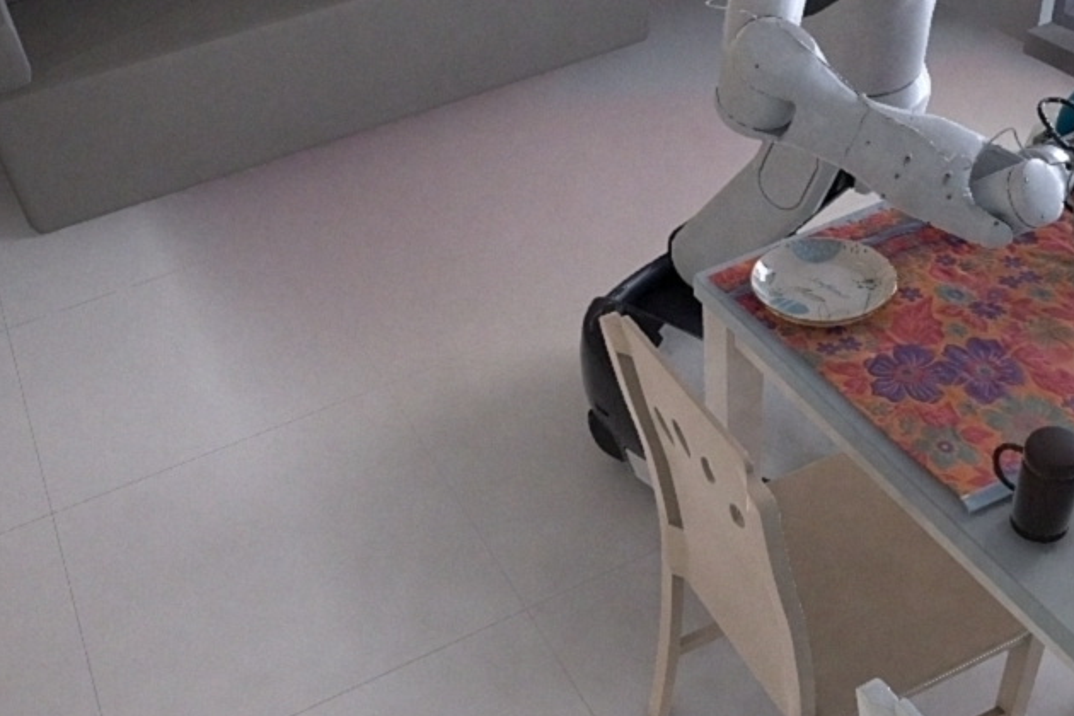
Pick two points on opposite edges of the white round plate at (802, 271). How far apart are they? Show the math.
Actual size ≈ 20.3 cm
Edge pixels: (750, 282), (896, 282)
Size in the image = 896 - 750 = 146 px
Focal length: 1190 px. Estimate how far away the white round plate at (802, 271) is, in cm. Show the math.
Distance from the camera = focal length × actual size / size in the image = 1190 × 20.3 / 146 = 165.5 cm
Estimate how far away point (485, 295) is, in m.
3.10
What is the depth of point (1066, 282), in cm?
167.8
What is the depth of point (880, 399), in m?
1.54
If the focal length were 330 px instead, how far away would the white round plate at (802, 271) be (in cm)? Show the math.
Distance from the camera = focal length × actual size / size in the image = 330 × 20.3 / 146 = 45.9 cm
